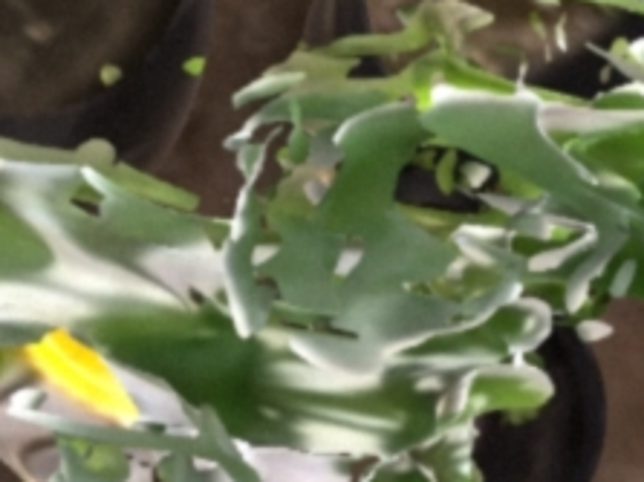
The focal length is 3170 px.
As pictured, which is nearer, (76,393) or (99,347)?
(99,347)

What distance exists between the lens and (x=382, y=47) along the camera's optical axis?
2.504ft

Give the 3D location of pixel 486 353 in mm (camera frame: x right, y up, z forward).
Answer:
(33, -22, 632)

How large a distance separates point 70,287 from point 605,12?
15.75 inches

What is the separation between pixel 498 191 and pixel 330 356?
0.292 meters

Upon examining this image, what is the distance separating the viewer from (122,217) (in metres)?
0.625

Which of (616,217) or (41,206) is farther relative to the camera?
(41,206)

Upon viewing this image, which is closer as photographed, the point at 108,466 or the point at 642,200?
the point at 642,200

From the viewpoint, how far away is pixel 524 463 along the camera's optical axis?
3.079ft

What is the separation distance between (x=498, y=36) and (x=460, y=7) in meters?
0.221

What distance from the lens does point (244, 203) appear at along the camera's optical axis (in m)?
0.553

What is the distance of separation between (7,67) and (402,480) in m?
0.347

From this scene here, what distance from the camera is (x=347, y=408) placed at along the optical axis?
25.28 inches

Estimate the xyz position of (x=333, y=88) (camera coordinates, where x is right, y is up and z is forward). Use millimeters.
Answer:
(3, 37, 760)

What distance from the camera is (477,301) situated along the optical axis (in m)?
0.554

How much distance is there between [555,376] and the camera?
0.950 metres

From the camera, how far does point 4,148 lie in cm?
78.9
